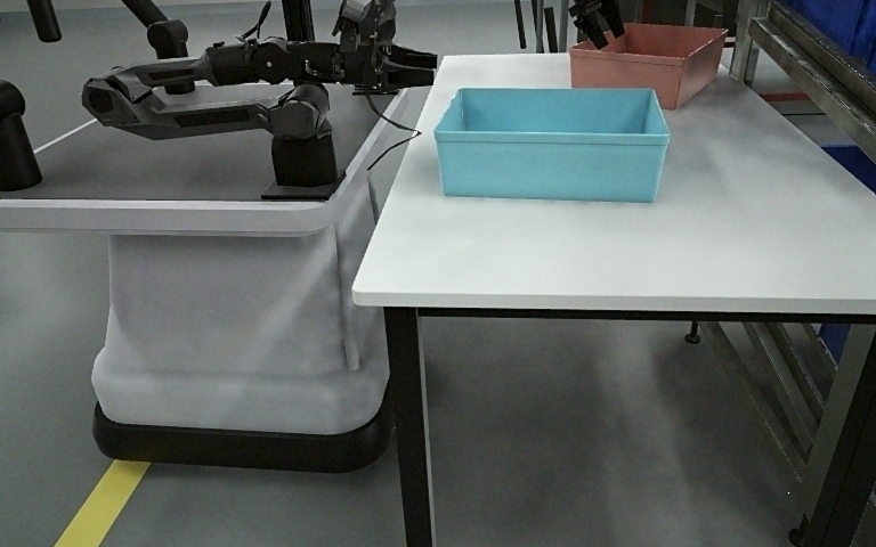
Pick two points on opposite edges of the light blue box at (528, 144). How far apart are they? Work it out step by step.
Real span: about 31.1 cm
Endpoints: (435, 143), (667, 146)
Apparent span = sqrt((667 - 435)^2 + (146 - 143)^2) = 232 px
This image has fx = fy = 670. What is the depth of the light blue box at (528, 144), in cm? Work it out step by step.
Depth = focal length * real span / apparent span = 670 * 31.1 / 232 = 89.8 cm
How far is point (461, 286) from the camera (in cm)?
76.3
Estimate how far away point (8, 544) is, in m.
1.355
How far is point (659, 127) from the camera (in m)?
0.954
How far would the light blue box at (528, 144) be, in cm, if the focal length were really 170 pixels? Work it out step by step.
Depth = focal length * real span / apparent span = 170 * 31.1 / 232 = 22.8 cm
